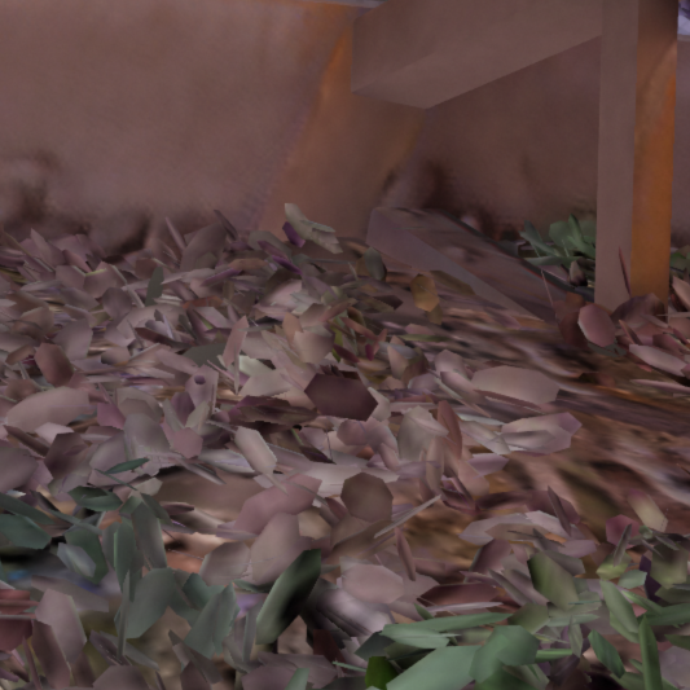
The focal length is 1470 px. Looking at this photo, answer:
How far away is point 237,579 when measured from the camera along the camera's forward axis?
1.013ft

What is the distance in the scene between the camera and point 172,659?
300 mm

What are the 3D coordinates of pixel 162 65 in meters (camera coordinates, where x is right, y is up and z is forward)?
(-0.076, 0.116, 0.615)

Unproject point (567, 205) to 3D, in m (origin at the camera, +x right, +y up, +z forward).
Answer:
(0.102, 0.064, 0.678)

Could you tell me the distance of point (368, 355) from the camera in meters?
0.38

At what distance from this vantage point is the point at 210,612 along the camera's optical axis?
299 mm

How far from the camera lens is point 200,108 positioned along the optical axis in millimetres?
621

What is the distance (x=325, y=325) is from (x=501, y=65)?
9.63 inches

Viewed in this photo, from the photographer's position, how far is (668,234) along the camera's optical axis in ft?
1.65

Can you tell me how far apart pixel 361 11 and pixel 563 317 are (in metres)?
0.20

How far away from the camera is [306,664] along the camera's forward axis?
0.945 ft

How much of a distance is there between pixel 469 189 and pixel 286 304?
23.4 cm

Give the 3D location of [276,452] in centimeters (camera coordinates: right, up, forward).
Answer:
(-1.6, -2.5, 33.7)

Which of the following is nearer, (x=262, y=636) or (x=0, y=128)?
(x=262, y=636)

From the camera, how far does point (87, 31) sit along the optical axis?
23.79 inches

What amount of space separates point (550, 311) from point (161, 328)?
0.18 metres

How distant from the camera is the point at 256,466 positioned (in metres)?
0.33

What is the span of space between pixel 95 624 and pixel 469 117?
402 mm

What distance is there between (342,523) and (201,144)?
331 mm
